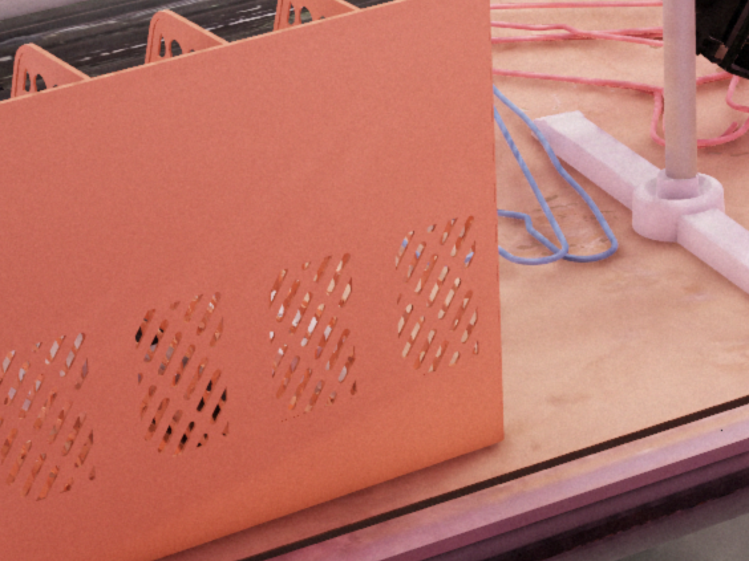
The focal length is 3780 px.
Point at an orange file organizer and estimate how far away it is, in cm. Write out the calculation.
Position in the image: (43, 234)
Edges: (163, 10), (287, 514)
Size in pixels = sqrt((287 - 163)^2 + (514 - 10)^2) = 519 px
True size ≈ 28.3 cm
Depth = focal length * true size / size in pixels = 3780 * 28.3 / 519 = 206.1 cm
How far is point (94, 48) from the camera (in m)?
2.737
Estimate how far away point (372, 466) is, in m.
2.074
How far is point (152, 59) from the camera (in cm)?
203.6
